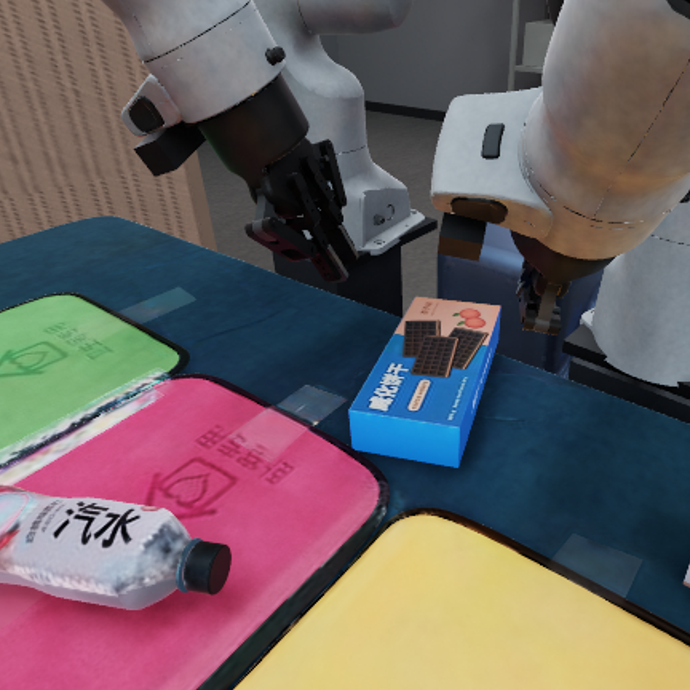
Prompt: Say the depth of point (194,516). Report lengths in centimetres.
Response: Somewhere near 47.6 centimetres.

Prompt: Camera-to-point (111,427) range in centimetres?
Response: The depth is 57.9 centimetres.

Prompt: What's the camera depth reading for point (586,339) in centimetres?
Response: Roughly 61.9 centimetres.

